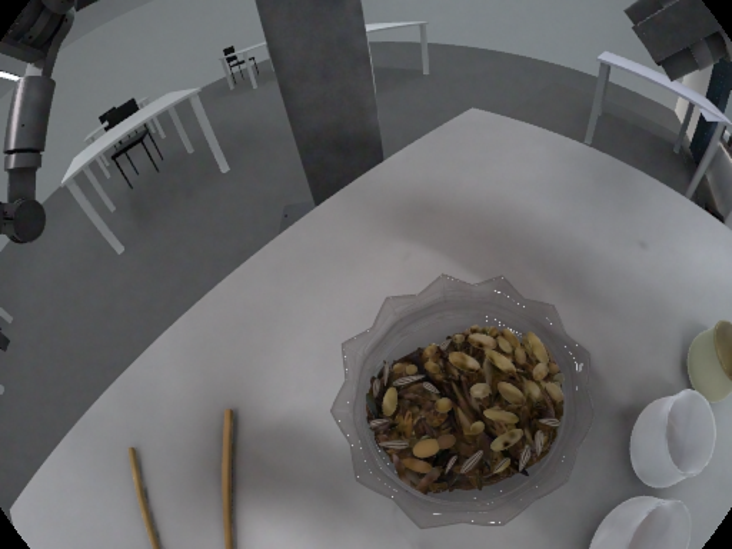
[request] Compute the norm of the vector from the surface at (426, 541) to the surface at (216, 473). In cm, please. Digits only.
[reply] 17.6
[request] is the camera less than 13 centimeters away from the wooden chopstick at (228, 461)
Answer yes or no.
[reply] no
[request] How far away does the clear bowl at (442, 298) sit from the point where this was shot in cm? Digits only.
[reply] 23.3
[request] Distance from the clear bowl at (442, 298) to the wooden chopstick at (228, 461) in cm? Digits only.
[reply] 22.3
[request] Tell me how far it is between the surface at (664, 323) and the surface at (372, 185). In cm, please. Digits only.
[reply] 41.4
